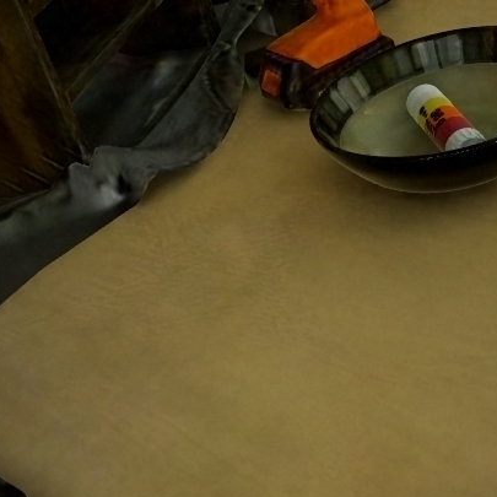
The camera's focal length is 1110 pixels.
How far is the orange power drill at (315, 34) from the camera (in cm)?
100.1
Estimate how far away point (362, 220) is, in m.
0.81
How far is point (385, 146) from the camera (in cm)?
86.3
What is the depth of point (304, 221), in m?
0.83
